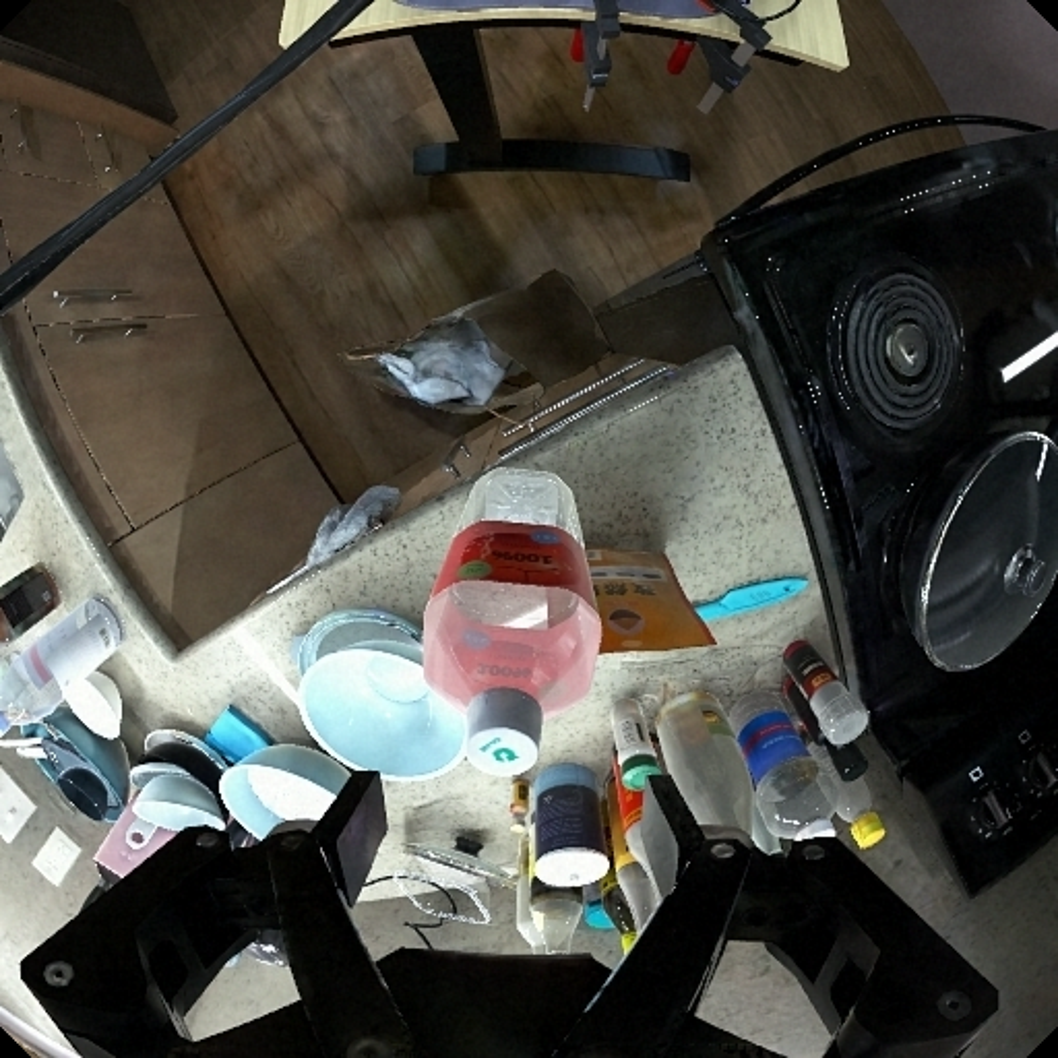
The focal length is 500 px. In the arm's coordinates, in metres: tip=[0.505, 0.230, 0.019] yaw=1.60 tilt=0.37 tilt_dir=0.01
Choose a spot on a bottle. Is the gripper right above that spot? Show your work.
Bottle: at (488, 604)
Going straight down, the gripper lands at: (519, 620)
Gap right in the picture ≈ -0.014 m
Gap up in the picture ≈ 0.005 m
Picture right, in the arm's axes = (cos(yaw), sin(yaw)) = (cos(1.60), sin(1.60)) = (-0.029, 1.000)
Picture up, in the arm's axes = (-sin(yaw), cos(yaw)) = (-1.000, -0.029)
Move = gap right * picture right + gap up * picture up = -0.014 * (-0.029, 1.000) + 0.005 * (-1.000, -0.029) = (-0.005, -0.014) m
Target = tip + move = (0.505, 0.230) + (-0.005, -0.014) = (0.500, 0.216) m
Length of the move = sqrt((-0.005)^2 + (-0.014)^2) = 0.015 m
Lined up (within 0.02 m)? 0.015 < 0.02, so yes
